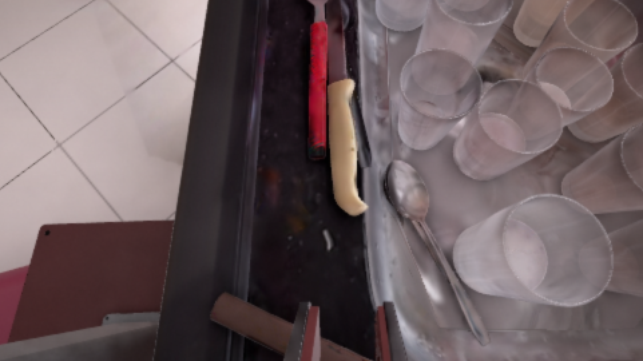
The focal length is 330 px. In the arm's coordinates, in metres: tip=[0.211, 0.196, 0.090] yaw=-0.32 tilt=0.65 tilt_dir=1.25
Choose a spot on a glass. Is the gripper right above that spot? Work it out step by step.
Glass: at (491, 261)
Spot straight below the gripper: (348, 308)
Gap right in the picture ≈ 0.100 m
Gap up in the picture ≈ 0.029 m
Picture right, in the arm's axes = (cos(yaw), sin(yaw)) = (cos(-0.32), sin(-0.32)) = (0.949, -0.315)
Picture up, in the arm's axes = (-sin(yaw), cos(yaw)) = (0.315, 0.949)
Move = gap right * picture right + gap up * picture up = 0.100 * (0.949, -0.315) + 0.029 * (0.315, 0.949) = (0.104, -0.004) m
New position = tip + move = (0.211, 0.196) + (0.104, -0.004) = (0.315, 0.192) m
Length of the move = sqrt(0.104^2 + (-0.004)^2) = 0.104 m
Lined up (within 0.02 m)? 0.104 >= 0.02, so no
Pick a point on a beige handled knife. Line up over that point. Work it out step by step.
Beige handled knife: at (342, 121)
Spot straight below the gripper: (348, 308)
Gap right in the picture ≈ -0.004 m
Gap up in the picture ≈ 0.120 m
Picture right, in the arm's axes = (cos(yaw), sin(yaw)) = (cos(-0.32), sin(-0.32)) = (0.949, -0.315)
Picture up, in the arm's axes = (-sin(yaw), cos(yaw)) = (0.315, 0.949)
Move = gap right * picture right + gap up * picture up = -0.004 * (0.949, -0.315) + 0.120 * (0.315, 0.949) = (0.034, 0.115) m
New position = tip + move = (0.211, 0.196) + (0.034, 0.115) = (0.245, 0.311) m
Length of the move = sqrt(0.034^2 + 0.115^2) = 0.120 m
Already lined up (within 0.02 m)? 0.120 >= 0.02, so no
